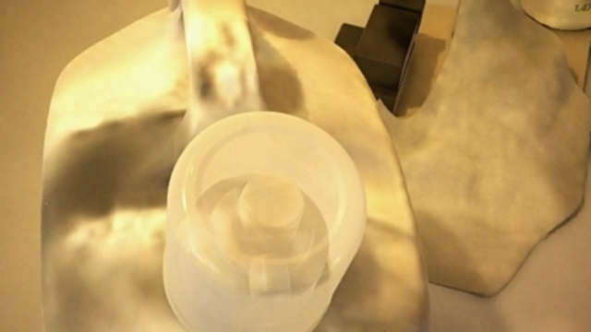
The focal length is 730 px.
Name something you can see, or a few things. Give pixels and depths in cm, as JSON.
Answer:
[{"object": "translucent measuring cup", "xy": [272, 211], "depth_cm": 21.9}]

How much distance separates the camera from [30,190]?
547 millimetres

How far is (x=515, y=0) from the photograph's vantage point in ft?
2.443

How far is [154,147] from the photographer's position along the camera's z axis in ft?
1.004

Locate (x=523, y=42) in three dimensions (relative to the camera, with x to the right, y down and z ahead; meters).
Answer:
(0.193, -0.104, 0.620)

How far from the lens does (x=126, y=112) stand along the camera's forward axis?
324 mm

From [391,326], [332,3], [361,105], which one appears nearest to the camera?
[391,326]

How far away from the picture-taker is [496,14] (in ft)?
1.991

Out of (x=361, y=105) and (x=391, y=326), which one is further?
(x=361, y=105)

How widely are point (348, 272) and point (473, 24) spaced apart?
37.0 cm

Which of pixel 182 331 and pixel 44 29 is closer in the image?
pixel 182 331

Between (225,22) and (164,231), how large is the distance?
8.5 cm

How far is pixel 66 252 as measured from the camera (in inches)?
11.34

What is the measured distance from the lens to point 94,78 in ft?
1.138

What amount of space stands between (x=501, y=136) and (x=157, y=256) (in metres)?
0.374

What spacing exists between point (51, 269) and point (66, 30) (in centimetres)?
43.3

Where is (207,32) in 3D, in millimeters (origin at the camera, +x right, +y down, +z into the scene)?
(-34, -52, 283)

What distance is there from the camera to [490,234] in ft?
1.767
